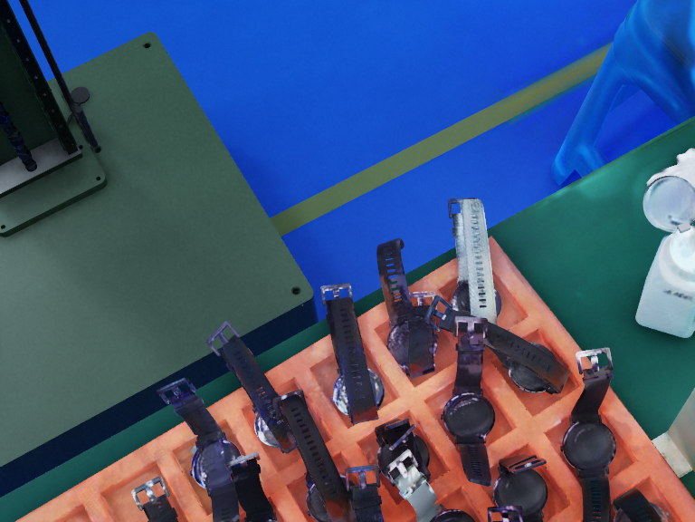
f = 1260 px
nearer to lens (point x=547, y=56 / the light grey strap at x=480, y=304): The light grey strap at x=480, y=304
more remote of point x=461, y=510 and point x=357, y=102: Point x=357, y=102
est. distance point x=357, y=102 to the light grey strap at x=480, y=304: 1.08 metres
